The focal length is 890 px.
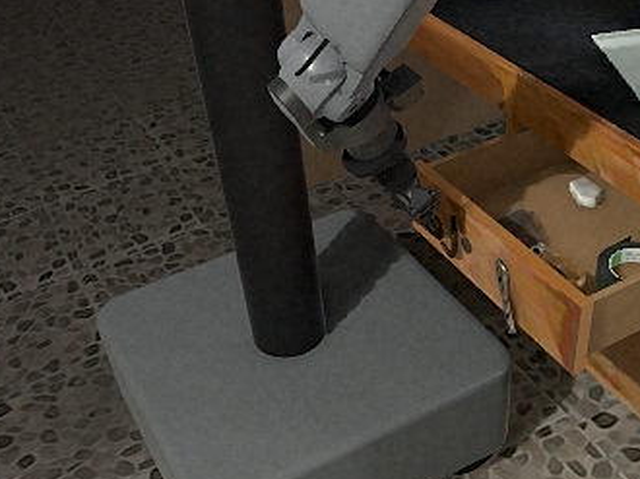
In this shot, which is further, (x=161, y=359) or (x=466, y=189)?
(x=161, y=359)

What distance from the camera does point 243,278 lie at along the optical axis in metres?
1.435

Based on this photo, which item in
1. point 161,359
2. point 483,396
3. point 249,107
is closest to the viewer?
point 249,107

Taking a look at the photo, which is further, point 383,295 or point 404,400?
point 383,295

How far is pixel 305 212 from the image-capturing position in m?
1.368

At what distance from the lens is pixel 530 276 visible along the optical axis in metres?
1.008

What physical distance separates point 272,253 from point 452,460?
1.583ft

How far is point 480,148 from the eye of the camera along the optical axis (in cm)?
121.5

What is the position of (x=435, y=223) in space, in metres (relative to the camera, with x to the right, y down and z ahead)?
(0.143, -0.018, 1.097)

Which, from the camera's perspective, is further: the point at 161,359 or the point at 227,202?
the point at 161,359

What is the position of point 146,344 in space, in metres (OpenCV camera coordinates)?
(-0.307, 0.187, 1.567)

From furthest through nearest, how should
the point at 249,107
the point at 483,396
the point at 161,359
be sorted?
1. the point at 161,359
2. the point at 483,396
3. the point at 249,107

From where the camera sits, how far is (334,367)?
4.833ft

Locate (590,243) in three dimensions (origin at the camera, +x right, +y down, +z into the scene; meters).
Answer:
(0.354, 0.006, 1.152)

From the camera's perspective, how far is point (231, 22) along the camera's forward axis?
3.754ft

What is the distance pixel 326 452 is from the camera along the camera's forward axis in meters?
1.333

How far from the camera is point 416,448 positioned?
141.9 cm

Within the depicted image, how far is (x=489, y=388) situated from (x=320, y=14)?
805 mm

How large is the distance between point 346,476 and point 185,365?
34.5 centimetres

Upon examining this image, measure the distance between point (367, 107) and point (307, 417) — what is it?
61.9 centimetres

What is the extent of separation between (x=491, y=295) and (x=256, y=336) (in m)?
0.521

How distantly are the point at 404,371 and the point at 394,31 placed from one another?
2.573 ft

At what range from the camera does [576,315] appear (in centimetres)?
94.7
